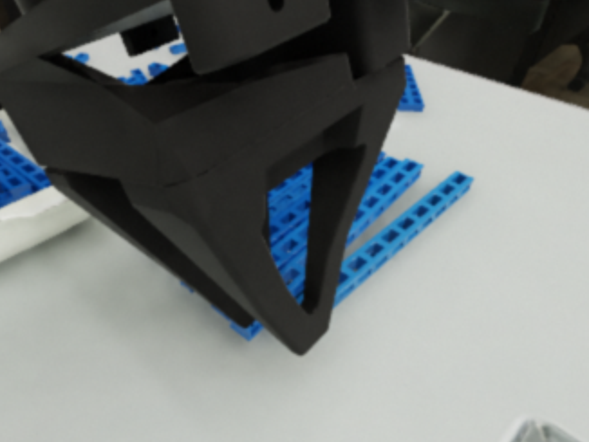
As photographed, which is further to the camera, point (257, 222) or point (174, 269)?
point (174, 269)

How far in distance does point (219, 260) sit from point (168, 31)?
0.100 meters

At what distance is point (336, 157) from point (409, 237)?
0.309 feet

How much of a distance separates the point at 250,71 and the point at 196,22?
0.066 meters

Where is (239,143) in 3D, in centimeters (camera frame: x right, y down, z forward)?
(-0.9, -1.2, 6.7)

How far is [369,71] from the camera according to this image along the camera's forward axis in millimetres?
88

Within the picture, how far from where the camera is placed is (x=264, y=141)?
2.78 inches

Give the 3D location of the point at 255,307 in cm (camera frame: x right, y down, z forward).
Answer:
(-1.0, 2.1, 9.5)

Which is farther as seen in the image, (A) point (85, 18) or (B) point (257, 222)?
(B) point (257, 222)

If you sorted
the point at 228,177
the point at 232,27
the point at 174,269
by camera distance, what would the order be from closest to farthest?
the point at 232,27, the point at 228,177, the point at 174,269

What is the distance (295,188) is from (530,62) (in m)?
1.378

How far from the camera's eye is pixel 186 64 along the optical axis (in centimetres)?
12.5

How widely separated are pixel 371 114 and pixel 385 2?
0.067 ft

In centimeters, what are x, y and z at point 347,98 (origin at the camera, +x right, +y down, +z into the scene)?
(0.9, -2.3, 8.6)

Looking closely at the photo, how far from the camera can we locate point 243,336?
0.478 feet

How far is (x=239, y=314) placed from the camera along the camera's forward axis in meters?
0.137

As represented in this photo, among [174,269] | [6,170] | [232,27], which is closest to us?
[232,27]

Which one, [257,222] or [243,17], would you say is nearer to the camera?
[243,17]

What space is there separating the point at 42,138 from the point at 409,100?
0.239 m

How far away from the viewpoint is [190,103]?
6.2 centimetres

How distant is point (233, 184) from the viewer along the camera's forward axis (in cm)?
6.7

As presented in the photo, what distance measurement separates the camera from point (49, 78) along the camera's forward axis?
75 mm

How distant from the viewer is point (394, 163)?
8.94 inches
